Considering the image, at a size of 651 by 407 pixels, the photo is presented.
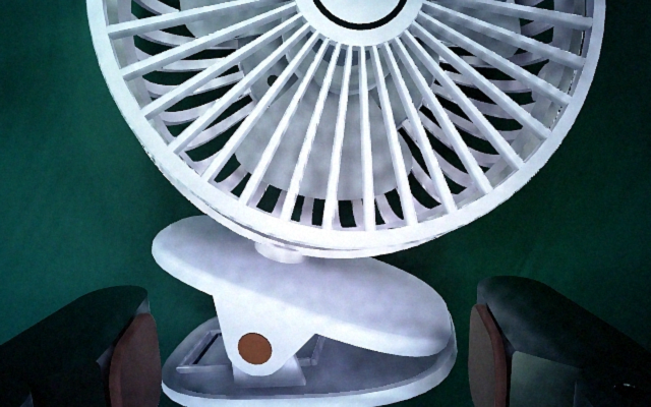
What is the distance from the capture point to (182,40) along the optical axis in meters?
0.161

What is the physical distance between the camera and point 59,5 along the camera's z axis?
0.186 metres

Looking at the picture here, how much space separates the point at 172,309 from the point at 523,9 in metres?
0.187

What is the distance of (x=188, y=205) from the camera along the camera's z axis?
204 mm

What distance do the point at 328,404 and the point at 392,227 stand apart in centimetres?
5.7

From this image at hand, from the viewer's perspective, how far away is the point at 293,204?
0.115 m

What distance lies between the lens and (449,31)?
0.387ft

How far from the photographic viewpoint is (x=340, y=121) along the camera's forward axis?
116mm

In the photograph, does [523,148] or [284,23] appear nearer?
[284,23]

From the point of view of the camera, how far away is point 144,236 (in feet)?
0.679

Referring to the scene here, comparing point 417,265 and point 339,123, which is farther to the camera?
point 417,265

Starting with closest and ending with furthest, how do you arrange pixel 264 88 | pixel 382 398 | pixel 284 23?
pixel 284 23
pixel 382 398
pixel 264 88

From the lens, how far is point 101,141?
0.198 meters

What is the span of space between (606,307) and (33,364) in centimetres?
23.1

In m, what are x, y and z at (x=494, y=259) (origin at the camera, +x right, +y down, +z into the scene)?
(0.079, 0.026, 0.211)

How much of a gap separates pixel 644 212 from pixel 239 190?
18.4 cm

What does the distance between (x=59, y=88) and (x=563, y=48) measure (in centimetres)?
19.3

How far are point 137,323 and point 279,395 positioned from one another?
0.049 metres

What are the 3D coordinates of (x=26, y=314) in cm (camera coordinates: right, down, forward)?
(-14.1, 5.3, 21.4)

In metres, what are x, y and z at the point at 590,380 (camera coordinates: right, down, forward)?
(0.051, 0.034, 0.086)

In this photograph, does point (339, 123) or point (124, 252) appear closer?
point (339, 123)

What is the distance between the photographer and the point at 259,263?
0.504 feet

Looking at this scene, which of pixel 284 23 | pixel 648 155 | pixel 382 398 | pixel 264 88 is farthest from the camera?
pixel 648 155
